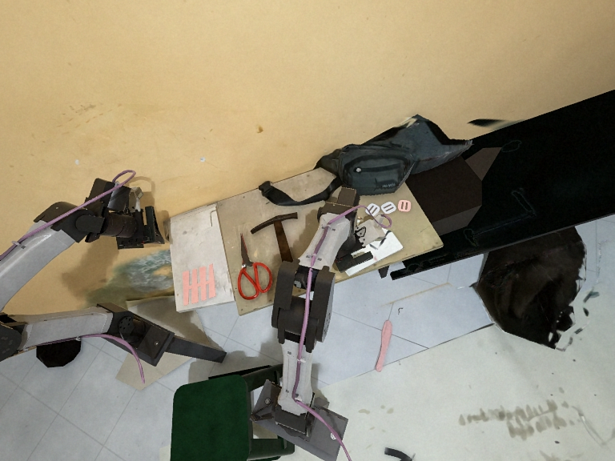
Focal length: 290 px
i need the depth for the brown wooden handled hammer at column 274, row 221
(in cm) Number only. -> 97.2
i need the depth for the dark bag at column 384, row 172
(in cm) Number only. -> 88.0
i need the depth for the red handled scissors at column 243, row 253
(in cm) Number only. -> 94.1
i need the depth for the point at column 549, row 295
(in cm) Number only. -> 121.5
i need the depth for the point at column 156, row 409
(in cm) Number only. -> 135.4
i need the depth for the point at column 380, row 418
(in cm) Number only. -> 122.0
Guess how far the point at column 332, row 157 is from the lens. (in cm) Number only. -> 103.1
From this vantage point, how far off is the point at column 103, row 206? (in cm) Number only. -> 65.6
